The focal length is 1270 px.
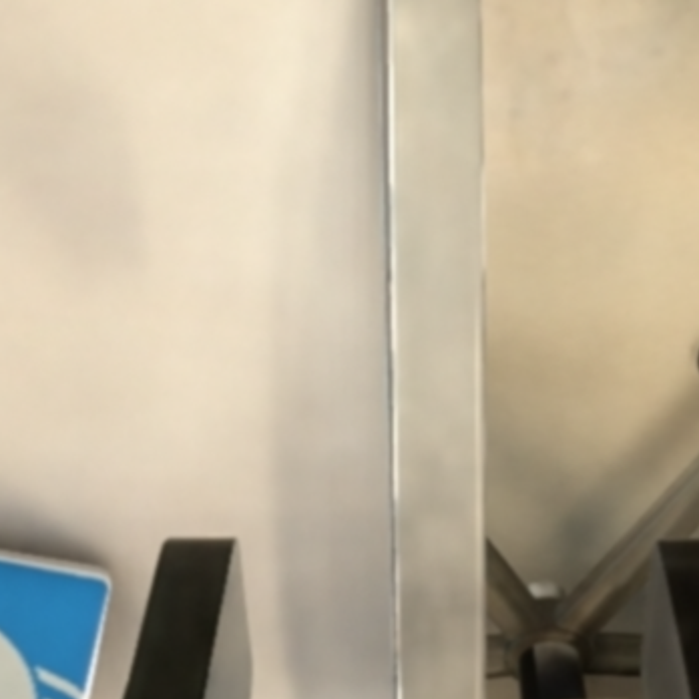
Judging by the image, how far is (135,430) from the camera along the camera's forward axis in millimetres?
176

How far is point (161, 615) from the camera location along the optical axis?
11.8 centimetres

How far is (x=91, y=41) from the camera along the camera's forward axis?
0.460ft

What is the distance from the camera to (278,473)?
0.180 m

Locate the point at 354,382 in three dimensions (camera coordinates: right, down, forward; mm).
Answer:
(1, 4, 170)

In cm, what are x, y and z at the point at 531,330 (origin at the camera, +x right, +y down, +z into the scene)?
(17.3, -1.9, 120.1)

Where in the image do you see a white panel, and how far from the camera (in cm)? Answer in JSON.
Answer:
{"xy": [452, 165], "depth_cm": 12.4}

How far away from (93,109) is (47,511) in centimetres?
6.6

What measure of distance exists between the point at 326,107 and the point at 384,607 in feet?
0.281

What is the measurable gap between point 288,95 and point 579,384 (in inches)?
44.24

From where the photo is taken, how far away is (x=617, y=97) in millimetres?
1043

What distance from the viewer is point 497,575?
1.222 m

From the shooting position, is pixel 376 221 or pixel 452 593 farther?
pixel 376 221

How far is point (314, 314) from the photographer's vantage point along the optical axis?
0.163 meters

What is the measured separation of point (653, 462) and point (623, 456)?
33 mm

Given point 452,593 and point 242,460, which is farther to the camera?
point 242,460

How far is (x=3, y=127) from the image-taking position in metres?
0.147

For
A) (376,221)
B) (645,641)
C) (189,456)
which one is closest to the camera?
(645,641)
